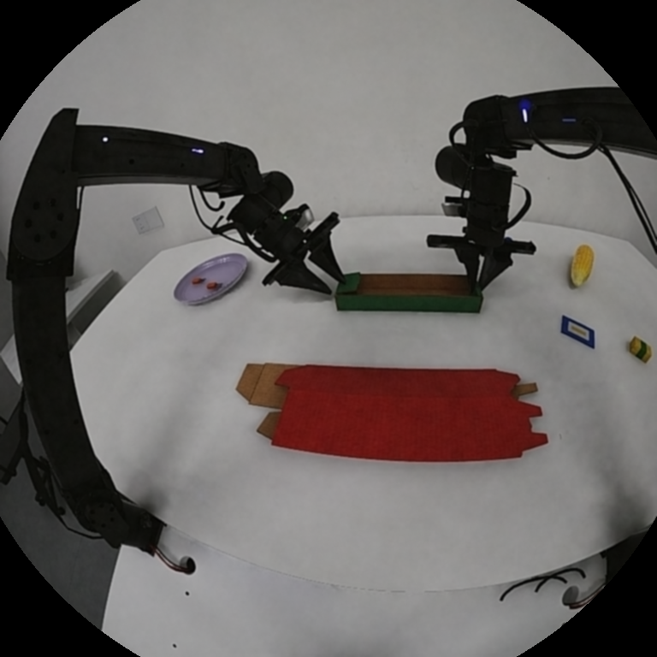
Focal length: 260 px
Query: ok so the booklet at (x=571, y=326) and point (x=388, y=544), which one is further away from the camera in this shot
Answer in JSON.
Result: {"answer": "booklet at (x=571, y=326)"}
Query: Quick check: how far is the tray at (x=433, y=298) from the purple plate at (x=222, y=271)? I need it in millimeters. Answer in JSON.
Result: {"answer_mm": 494}
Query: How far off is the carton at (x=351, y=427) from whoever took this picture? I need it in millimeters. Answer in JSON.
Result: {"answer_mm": 244}
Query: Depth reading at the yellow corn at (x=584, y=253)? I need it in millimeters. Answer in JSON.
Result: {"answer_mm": 350}
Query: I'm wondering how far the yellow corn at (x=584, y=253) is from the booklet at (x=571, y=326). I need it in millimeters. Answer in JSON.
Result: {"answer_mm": 229}
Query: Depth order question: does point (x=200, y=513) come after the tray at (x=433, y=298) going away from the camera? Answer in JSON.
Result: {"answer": false}
